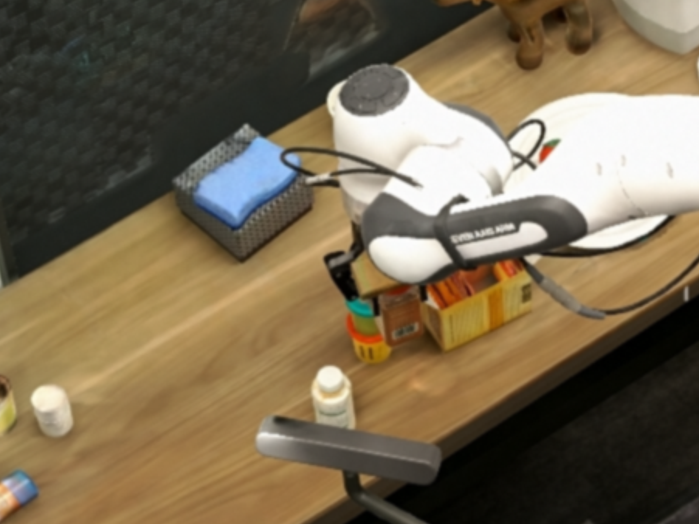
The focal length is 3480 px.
| d(the blue kitchen sponge near column 234, row 199, the surface at column 679, row 338) | 1.3 m. |
| the white planter machine near column 679, row 30 distance from lens | 4.0 m. |
| the blue kitchen sponge near column 234, row 199 z distance from camera | 3.8 m. |
| the surface at column 217, row 424 z distance from camera | 3.8 m. |
| spatial distance the white planter machine near column 679, row 30 to the surface at column 664, row 182 | 0.9 m. |
| the surface at column 189, row 506 depth estimate | 3.7 m. |
| the surface at column 478, row 386 distance to camera | 3.8 m. |
| camera depth of the surface at column 602, row 175 | 3.2 m. |
